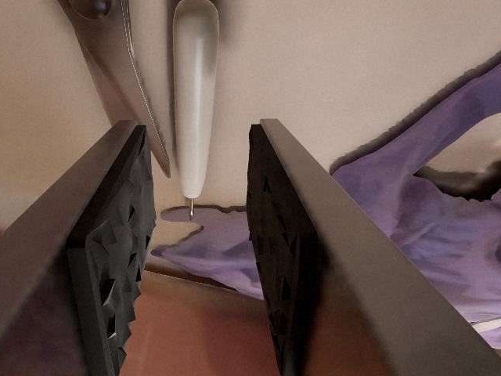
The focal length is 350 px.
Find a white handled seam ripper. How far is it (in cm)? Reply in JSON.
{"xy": [195, 44], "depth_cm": 8.0}
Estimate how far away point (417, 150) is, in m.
0.119
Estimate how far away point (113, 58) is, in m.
0.087
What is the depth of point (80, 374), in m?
0.040
